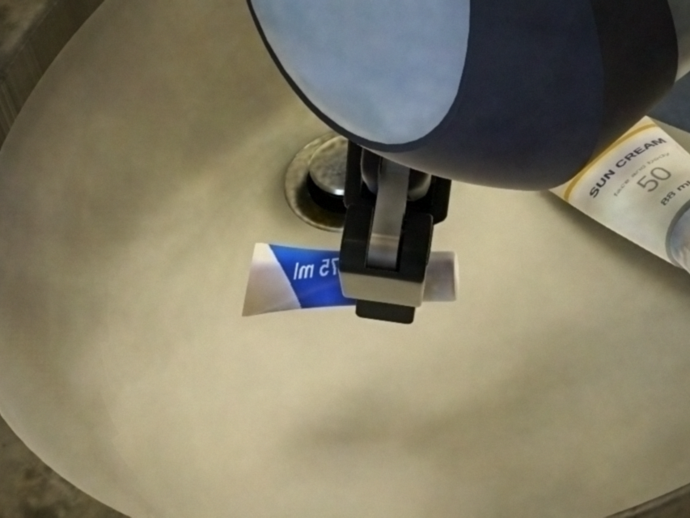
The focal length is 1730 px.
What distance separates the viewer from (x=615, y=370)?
69.9 centimetres

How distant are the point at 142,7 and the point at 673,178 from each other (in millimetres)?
231

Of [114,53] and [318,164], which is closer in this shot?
[114,53]

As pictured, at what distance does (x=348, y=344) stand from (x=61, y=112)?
0.512ft

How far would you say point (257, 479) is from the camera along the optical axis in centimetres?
67.8

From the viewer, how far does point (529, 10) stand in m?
0.301

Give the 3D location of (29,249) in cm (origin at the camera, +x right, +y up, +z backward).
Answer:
(-12.2, 0.4, -67.1)

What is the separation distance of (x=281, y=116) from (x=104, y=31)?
0.125 metres

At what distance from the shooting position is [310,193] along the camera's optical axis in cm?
80.0

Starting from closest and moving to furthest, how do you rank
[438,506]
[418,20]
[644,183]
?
[418,20], [438,506], [644,183]

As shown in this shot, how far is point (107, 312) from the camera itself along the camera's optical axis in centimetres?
71.2

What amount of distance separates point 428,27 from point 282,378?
0.430m

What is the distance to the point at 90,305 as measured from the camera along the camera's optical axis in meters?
0.703

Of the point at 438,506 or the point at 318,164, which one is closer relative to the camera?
the point at 438,506

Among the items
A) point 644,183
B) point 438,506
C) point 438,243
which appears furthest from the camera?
point 438,243

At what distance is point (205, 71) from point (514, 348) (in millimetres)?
185

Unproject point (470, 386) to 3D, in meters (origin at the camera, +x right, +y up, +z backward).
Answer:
(0.052, -0.052, -0.711)

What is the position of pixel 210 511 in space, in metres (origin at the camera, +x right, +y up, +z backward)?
(-0.051, -0.095, -0.655)

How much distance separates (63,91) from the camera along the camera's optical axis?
0.693m

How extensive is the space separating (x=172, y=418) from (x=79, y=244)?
0.263 feet

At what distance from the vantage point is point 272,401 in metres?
0.716

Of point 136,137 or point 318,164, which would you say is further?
point 318,164

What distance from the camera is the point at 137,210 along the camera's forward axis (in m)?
0.745
